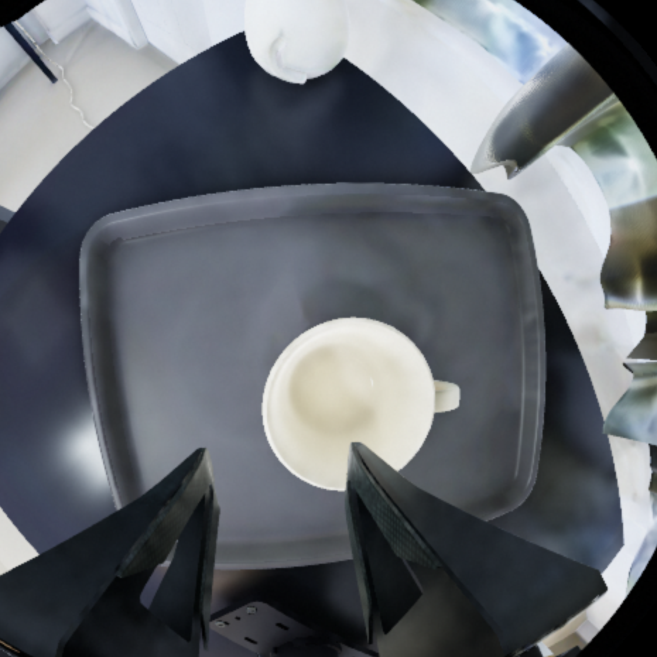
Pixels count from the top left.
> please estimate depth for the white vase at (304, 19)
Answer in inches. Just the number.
5.7
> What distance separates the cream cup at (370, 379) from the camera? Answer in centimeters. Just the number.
21.1
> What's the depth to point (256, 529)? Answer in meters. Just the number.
0.205
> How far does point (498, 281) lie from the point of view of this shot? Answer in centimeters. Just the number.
23.8
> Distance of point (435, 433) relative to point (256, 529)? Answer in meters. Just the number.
0.159
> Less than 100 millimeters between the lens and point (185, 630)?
Yep.
